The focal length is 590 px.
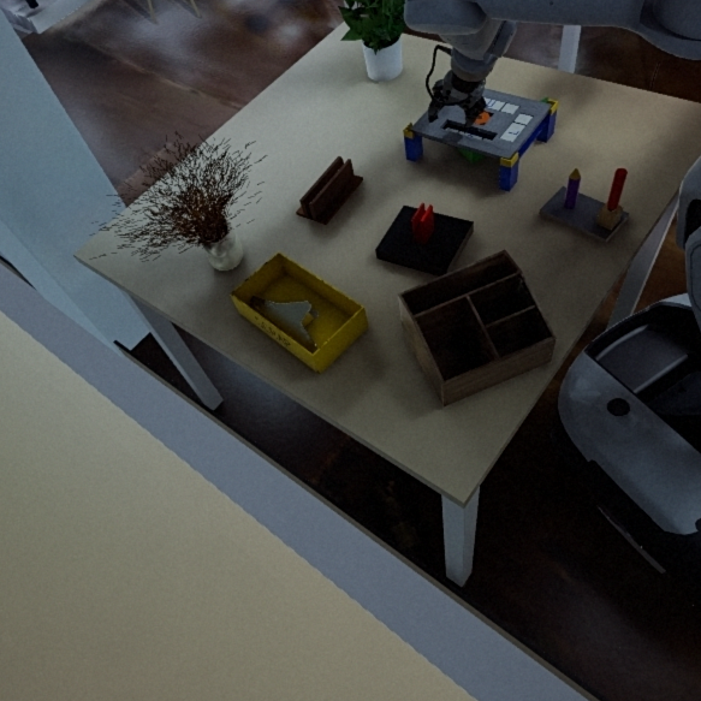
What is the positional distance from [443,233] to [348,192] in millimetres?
257

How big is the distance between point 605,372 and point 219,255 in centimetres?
93.0

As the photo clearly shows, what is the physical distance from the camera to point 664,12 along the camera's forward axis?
65.0 cm

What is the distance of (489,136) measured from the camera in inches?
49.04

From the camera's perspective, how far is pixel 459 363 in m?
1.01

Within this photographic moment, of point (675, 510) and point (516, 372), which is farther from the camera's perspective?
point (675, 510)

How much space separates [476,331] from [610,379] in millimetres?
598

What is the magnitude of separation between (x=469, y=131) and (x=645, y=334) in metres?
0.75

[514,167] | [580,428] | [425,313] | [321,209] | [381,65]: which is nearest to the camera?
[425,313]

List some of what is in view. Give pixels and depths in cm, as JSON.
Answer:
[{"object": "green leafy plant", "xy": [381, 24], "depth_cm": 143.8}, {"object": "brown wooden organizer box", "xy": [491, 334], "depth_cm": 95.4}, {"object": "panel", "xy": [497, 120], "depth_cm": 123.1}, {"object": "dried brown sprigs", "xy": [225, 250], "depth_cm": 118.2}, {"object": "bin", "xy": [278, 275], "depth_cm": 118.3}, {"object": "black block", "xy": [425, 239], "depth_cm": 113.2}]

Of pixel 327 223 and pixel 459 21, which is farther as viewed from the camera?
pixel 327 223

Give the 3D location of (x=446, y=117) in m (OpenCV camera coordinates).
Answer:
(0.205, -0.498, 1.265)

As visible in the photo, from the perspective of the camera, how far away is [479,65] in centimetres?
103.5

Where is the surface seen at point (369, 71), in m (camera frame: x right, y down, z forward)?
(0.049, -0.709, 1.503)

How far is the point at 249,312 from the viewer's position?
109.7cm

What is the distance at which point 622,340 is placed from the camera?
5.180 ft

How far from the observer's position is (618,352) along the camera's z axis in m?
1.56

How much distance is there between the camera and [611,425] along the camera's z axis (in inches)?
51.97
